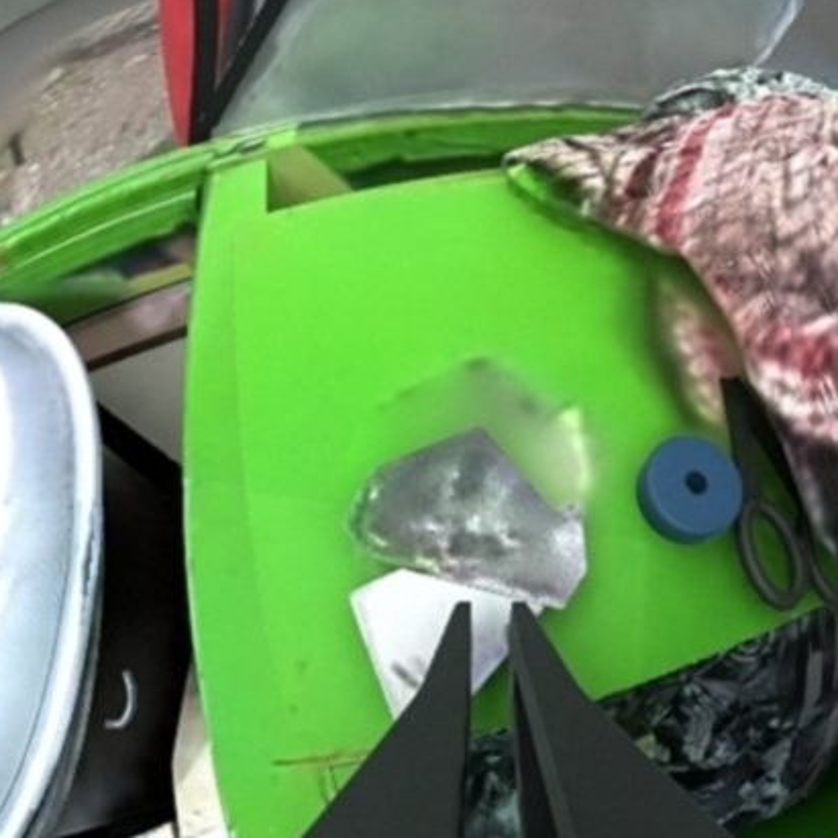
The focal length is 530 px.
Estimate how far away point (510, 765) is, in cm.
16.5
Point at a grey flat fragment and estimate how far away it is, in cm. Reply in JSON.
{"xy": [441, 496], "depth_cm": 14.7}
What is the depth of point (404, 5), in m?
0.217
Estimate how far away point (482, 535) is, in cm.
14.3
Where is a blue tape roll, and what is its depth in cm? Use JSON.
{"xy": [677, 506], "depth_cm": 14.0}
